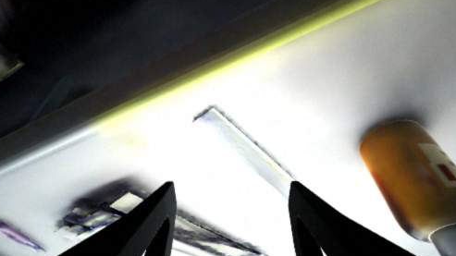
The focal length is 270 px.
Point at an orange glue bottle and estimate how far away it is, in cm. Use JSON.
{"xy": [400, 145], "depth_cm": 25.5}
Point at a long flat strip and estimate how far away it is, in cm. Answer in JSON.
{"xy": [237, 144], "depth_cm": 29.5}
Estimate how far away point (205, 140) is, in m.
0.29
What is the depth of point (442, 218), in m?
0.21
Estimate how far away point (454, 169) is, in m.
0.23
